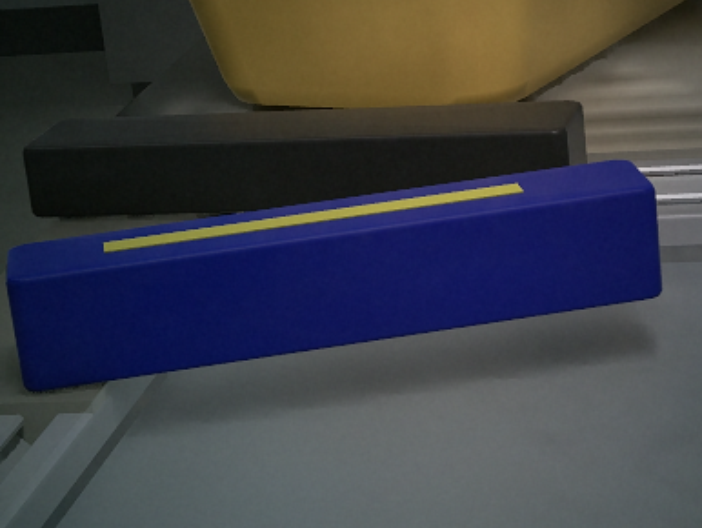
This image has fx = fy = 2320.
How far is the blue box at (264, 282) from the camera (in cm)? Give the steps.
True size ≈ 16.8 cm
Edge pixels: (12, 320), (658, 223)
Size in the image = √((658 - 12)² + (320 - 223)²) = 653 px
Depth = focal length · true size / size in the image = 2320 · 16.8 / 653 = 59.7 cm
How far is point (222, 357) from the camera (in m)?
0.60
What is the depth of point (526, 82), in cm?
81.4
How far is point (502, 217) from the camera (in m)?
0.60
